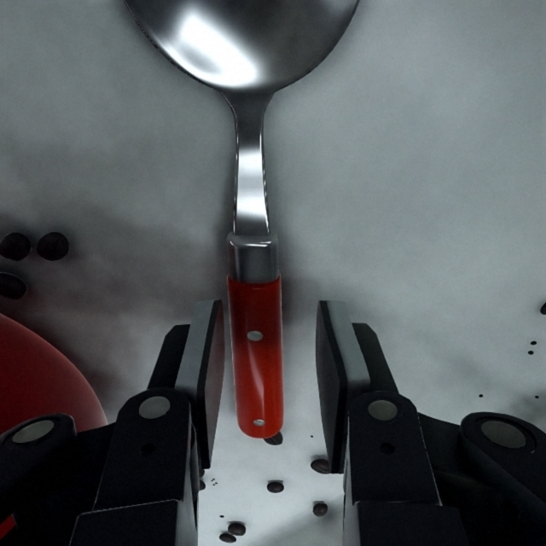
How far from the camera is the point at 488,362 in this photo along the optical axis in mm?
150

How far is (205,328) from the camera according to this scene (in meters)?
0.102

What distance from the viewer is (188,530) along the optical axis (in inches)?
2.60

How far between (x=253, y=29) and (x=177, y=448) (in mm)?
74

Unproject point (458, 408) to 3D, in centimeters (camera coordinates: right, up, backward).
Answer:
(7.1, -5.2, -17.1)

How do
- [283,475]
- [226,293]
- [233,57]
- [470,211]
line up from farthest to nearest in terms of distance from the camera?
[283,475], [226,293], [470,211], [233,57]

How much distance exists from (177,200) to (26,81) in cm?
3.9

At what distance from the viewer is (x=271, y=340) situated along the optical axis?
131 mm

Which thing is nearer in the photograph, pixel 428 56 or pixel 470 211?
pixel 428 56

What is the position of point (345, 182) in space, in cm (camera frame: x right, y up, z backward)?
(1.7, 2.2, -10.5)

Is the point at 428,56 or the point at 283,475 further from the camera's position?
the point at 283,475

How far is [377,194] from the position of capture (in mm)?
107

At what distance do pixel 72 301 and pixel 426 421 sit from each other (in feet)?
0.359

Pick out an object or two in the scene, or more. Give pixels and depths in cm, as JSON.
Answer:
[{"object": "spoon", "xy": [246, 54], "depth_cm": 8.4}, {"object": "coffee bean", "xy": [18, 247], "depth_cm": 11.8}]

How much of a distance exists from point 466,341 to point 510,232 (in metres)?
0.045

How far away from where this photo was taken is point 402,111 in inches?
3.66

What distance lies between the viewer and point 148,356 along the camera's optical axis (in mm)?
157

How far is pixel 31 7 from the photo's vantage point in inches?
3.27
